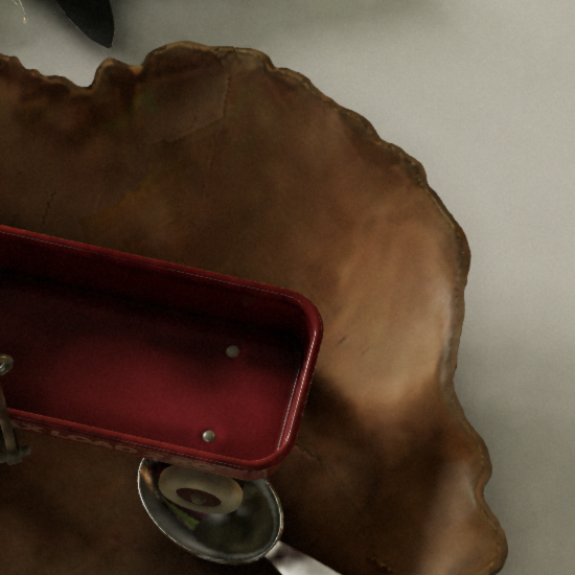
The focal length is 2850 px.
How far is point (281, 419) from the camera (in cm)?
72.7
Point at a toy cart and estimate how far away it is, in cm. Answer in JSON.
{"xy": [163, 353], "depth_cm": 73.2}
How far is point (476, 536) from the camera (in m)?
0.711
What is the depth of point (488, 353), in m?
0.787
